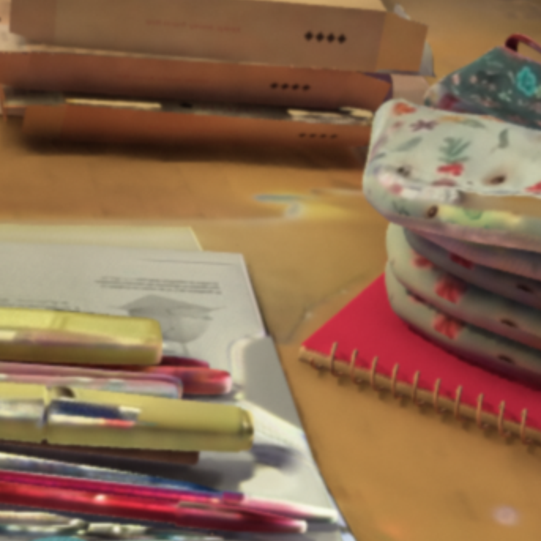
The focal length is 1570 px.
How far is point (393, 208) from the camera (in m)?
0.65
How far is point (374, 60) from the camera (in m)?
0.85
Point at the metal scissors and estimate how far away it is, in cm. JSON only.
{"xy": [43, 524], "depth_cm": 53.8}
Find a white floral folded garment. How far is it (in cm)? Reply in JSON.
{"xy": [537, 205], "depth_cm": 61.7}
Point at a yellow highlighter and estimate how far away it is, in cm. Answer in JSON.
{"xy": [134, 428], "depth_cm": 57.2}
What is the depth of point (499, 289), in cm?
65.7
